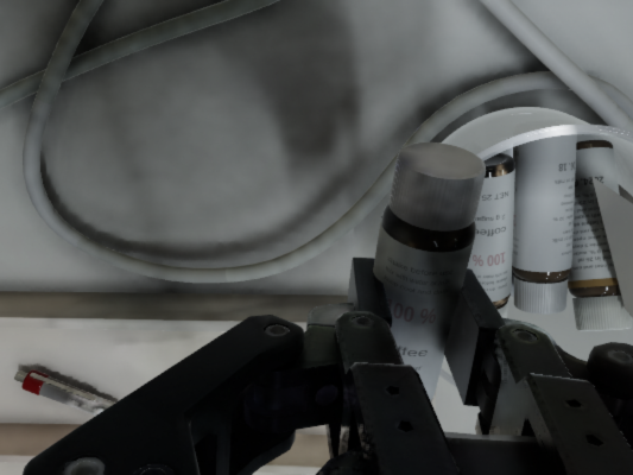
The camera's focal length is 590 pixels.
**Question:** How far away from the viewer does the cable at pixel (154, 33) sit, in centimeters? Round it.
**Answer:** 25 centimeters

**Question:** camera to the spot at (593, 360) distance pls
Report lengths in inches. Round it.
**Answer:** 5 inches

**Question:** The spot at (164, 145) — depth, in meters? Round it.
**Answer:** 0.28 meters

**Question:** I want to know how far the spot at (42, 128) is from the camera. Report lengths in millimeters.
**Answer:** 265 millimeters

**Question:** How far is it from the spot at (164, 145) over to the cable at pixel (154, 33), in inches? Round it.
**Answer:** 2 inches

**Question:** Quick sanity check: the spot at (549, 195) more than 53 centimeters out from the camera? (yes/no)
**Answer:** no

